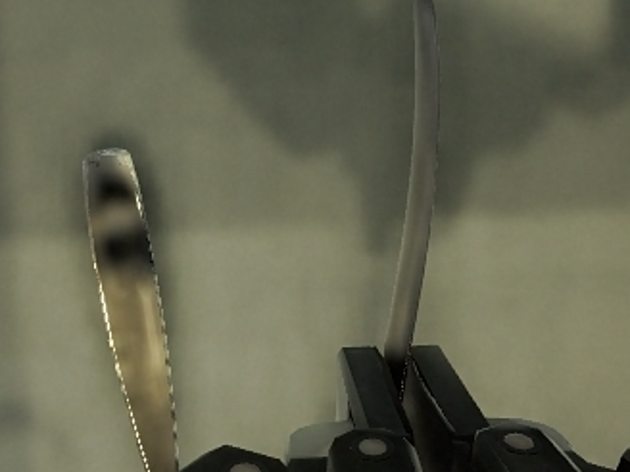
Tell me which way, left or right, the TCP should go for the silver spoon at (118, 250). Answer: Left
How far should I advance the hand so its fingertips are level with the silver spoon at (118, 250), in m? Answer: 0.027 m
